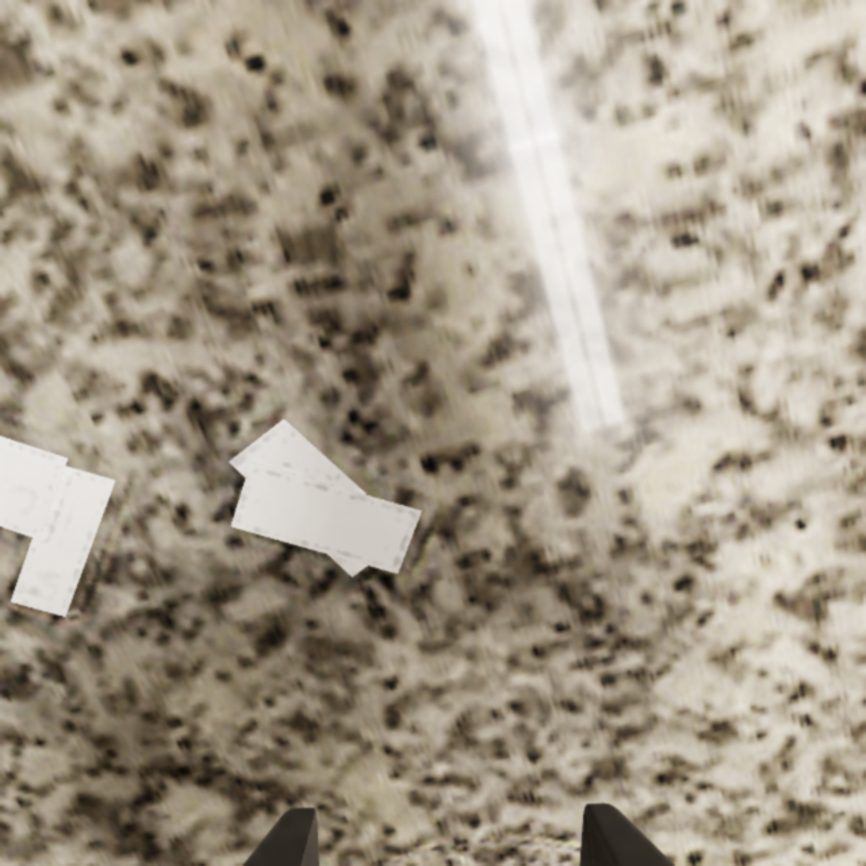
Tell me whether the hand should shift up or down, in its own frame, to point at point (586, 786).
down
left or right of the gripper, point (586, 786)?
right
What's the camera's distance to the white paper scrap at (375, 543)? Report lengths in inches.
5.6 inches
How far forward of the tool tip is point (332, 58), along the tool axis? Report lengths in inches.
1.9 inches
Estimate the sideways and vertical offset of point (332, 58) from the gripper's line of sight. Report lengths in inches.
left: 0.5 inches / up: 3.2 inches
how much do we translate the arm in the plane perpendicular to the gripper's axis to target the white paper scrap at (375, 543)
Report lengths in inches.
left: 0.4 inches / up: 0.6 inches
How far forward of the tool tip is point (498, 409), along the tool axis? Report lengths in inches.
1.9 inches
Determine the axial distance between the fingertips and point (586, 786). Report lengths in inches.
1.9 inches
